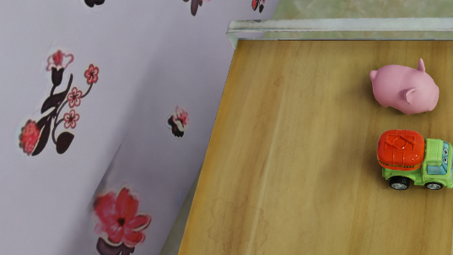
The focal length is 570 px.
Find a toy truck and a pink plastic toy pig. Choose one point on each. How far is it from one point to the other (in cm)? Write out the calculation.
Toy truck: at (423, 169), depth ≈ 36.6 cm
Pink plastic toy pig: at (412, 100), depth ≈ 39.4 cm
Difference in the image plane ≈ 4.9 cm
Depth difference = 39.4 - 36.6 = 2.8 cm
Distance = √(difference in the image plane² + depth difference²) = √(4.9² + 2.8²) = 5.6 cm
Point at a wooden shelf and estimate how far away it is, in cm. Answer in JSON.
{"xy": [290, 193], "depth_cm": 40.8}
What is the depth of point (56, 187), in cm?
59.5
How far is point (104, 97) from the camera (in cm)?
62.8
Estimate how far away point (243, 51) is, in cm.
47.5
